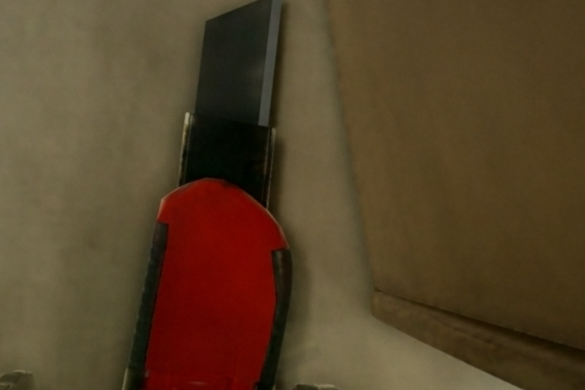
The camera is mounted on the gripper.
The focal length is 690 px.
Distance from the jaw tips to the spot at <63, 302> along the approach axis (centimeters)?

around 2.3 cm

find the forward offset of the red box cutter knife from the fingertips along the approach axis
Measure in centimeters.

around 1.9 cm

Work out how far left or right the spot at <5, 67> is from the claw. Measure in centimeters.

left: 4.2 cm

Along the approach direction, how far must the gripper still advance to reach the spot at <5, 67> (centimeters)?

around 6.2 cm

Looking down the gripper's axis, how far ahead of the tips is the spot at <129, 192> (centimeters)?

around 4.2 cm

